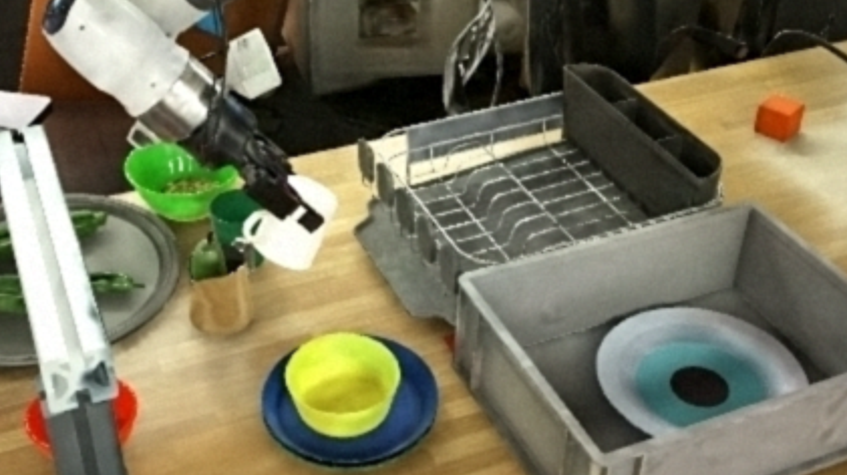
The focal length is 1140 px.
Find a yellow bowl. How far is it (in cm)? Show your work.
Pixel: (353, 387)
Edge pixels: (287, 385), (398, 385)
Size in the image = 398 - 287 = 111 px
Actual size ~ 11.6 cm
Depth = focal length * actual size / size in the image = 1140 * 11.6 / 111 = 119.1 cm
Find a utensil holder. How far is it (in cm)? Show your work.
Pixel: (596, 119)
Edge pixels: (604, 176), (659, 106)
Size in the image = sqrt((659 - 604)**2 + (176 - 106)**2) = 89 px
Actual size ~ 12.2 cm
Depth = focal length * actual size / size in the image = 1140 * 12.2 / 89 = 156.3 cm
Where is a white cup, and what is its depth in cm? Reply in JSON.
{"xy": [274, 232], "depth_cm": 124.0}
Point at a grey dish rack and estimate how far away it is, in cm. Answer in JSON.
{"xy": [489, 129], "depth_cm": 156.8}
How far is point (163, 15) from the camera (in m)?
1.157
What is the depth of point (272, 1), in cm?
315.8
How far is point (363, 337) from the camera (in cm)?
123.6
